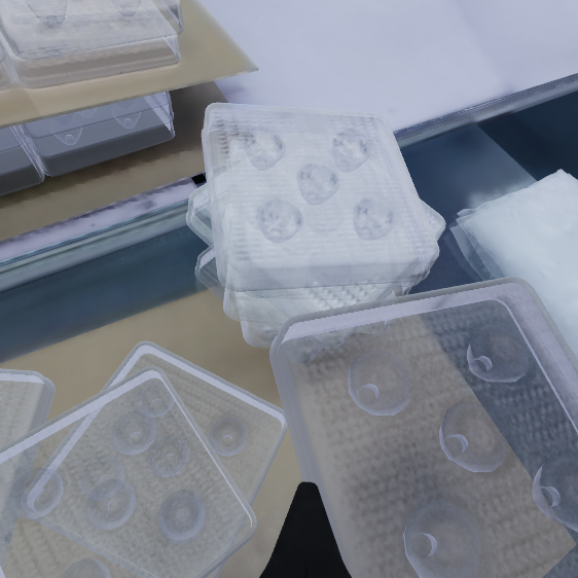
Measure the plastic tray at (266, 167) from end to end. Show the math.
Real span ≈ 10.2 cm
Edges: (208, 198), (414, 186)
Span in pixels = √((414 − 208)² + (198 − 186)²) = 206 px
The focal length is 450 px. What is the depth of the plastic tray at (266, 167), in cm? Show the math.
Distance from the camera = focal length × real span / span in pixels = 450 × 10.2 / 206 = 22.3 cm
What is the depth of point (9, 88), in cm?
26.1
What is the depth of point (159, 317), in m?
0.290
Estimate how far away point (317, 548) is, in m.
0.095
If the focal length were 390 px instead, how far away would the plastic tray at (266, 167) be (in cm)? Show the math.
Distance from the camera = focal length × real span / span in pixels = 390 × 10.2 / 206 = 19.3 cm
